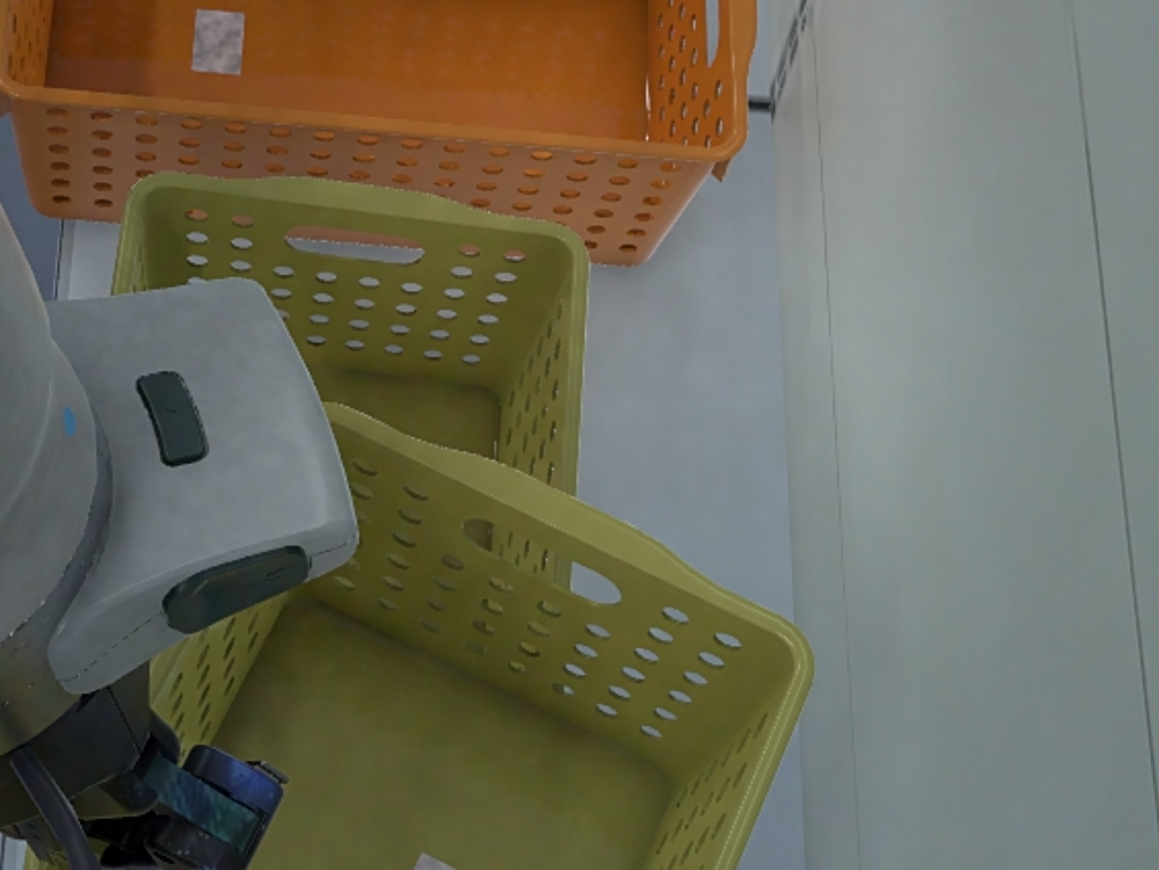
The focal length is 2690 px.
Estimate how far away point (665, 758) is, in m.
0.843
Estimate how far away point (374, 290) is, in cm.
100.1
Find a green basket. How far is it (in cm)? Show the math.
Pixel: (517, 399)
Endpoints: (127, 197), (584, 367)
Size in pixels = sqrt((584 - 127)**2 + (367 - 197)**2) = 488 px
Actual size ~ 17.1 cm
Depth = focal length * actual size / size in pixels = 2690 * 17.1 / 488 = 94.3 cm
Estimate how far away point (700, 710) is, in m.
0.809
